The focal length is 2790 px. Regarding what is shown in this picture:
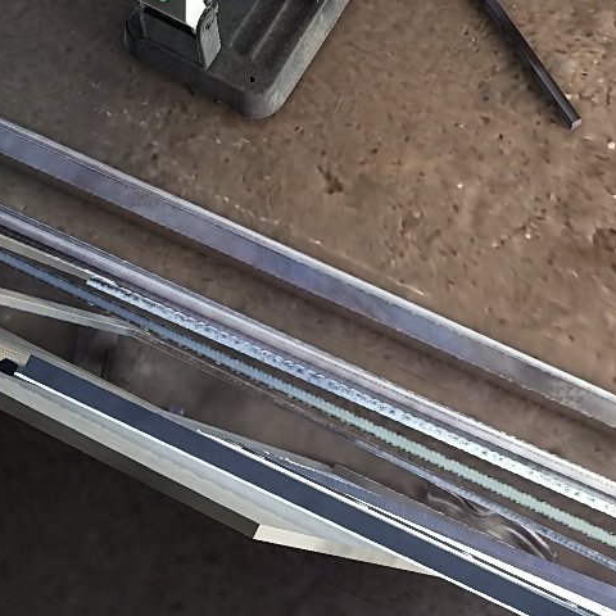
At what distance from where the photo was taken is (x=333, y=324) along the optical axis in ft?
13.632

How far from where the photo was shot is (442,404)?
13.454 feet

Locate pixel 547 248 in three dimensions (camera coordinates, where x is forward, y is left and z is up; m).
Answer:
(4.196, -0.360, 0.090)

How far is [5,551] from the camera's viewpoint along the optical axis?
402.8cm

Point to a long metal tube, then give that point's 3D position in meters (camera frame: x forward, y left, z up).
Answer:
(603, 485), at (3.987, -0.423, -0.254)

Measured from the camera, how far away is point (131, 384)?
4.125 meters

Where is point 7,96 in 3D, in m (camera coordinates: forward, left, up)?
(4.315, 0.463, 0.325)

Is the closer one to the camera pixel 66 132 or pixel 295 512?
pixel 295 512

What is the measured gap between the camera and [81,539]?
4.032 meters

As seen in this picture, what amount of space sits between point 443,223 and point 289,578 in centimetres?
60.2

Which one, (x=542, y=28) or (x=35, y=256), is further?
(x=542, y=28)

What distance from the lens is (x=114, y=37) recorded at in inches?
171.33

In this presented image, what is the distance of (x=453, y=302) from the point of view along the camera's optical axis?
416.5 centimetres

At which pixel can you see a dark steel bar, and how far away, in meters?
(546,85), 4.276 meters

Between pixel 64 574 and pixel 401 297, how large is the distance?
2.129ft

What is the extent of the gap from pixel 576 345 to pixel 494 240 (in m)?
0.209

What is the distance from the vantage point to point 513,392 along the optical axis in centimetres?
410.3

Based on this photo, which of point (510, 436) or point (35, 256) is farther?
point (510, 436)

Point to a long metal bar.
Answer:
[226,248]

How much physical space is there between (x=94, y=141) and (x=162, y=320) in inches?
12.47
